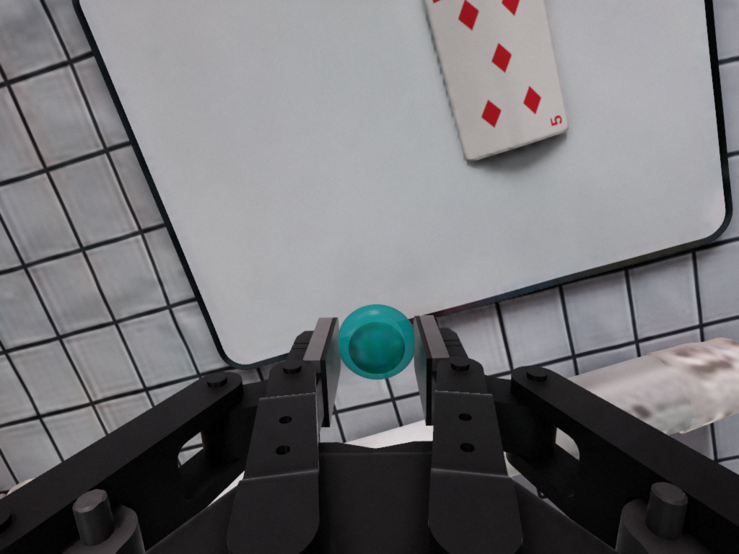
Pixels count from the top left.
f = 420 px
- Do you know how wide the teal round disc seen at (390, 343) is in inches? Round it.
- 1 inch
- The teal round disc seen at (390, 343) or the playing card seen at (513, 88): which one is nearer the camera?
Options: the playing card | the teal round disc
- the teal round disc
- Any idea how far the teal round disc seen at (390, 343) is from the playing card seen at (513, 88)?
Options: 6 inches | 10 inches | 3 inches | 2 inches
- 6 inches
